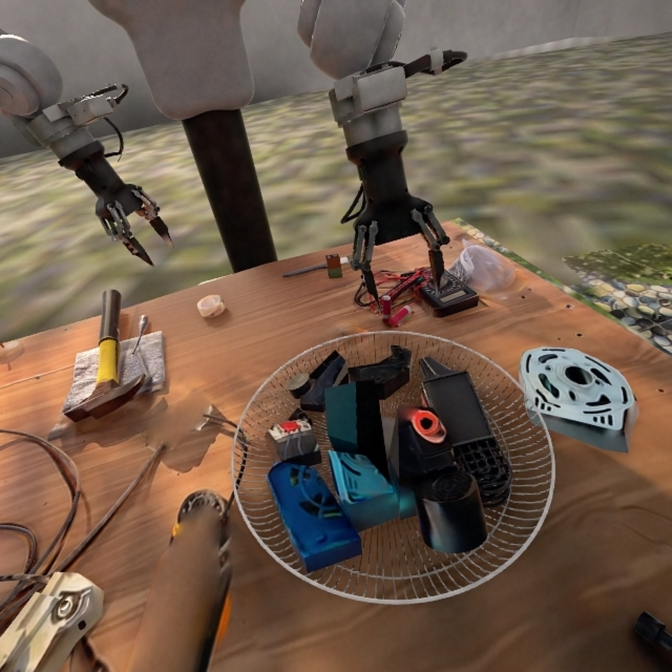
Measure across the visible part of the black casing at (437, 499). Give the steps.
Physical span ≈ 15.0 cm
Endpoints: (414, 406), (451, 553)
Span in the image = √((451 − 414)² + (553 − 406)²) = 152 px
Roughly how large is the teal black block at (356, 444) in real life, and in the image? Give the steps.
Physical span ≈ 15.8 cm
Endpoints: (345, 384), (371, 526)
Span in the image = √((371 − 345)² + (526 − 384)²) = 144 px
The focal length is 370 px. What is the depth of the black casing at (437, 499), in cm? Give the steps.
Depth = focal length × physical span / span in the image = 370 × 15.0 / 152 = 36.5 cm
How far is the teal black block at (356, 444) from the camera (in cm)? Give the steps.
Depth = focal length × physical span / span in the image = 370 × 15.8 / 144 = 40.6 cm
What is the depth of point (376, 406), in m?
0.423
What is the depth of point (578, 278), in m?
1.451
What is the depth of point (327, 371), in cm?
52.7
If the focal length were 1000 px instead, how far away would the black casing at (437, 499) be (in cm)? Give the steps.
Depth = focal length × physical span / span in the image = 1000 × 15.0 / 152 = 98.7 cm
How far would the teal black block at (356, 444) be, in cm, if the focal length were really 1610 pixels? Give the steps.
Depth = focal length × physical span / span in the image = 1610 × 15.8 / 144 = 176.7 cm
